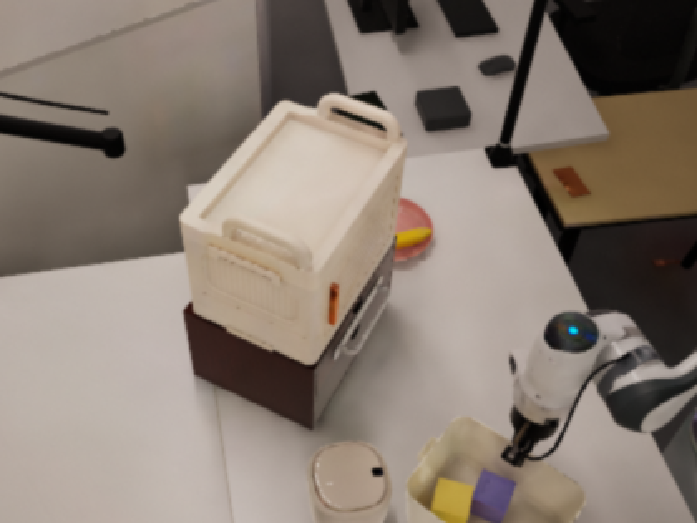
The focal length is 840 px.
distance camera to the spot at <20, 510> (meters):
1.5
the monitor at <377, 2> range from camera (meters):
2.6
closer to viewer the white trash bin at <352, 467> vs the small computer at <433, 118>:
white trash bin
the purple cube at <488, 483> depth from viewpoint (meters):
1.4
the brown chest at <239, 367> camera distance (meters):
1.5
